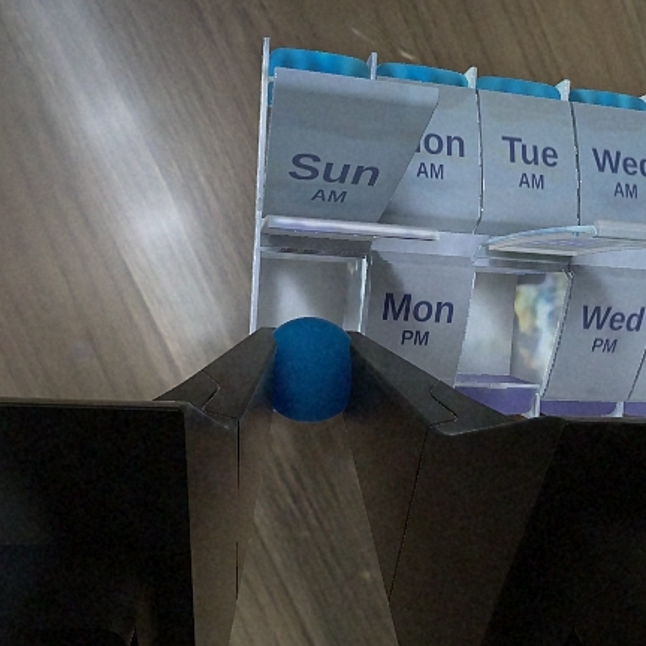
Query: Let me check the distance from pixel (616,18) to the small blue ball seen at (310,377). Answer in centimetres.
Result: about 18.0 centimetres
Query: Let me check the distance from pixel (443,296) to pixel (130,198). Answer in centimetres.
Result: about 10.2 centimetres
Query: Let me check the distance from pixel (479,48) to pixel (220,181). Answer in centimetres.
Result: about 10.3 centimetres
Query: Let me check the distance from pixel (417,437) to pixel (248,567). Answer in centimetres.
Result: about 11.9 centimetres
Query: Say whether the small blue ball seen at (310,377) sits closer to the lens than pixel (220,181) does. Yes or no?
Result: yes
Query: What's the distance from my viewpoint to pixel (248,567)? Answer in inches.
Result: about 6.0 inches
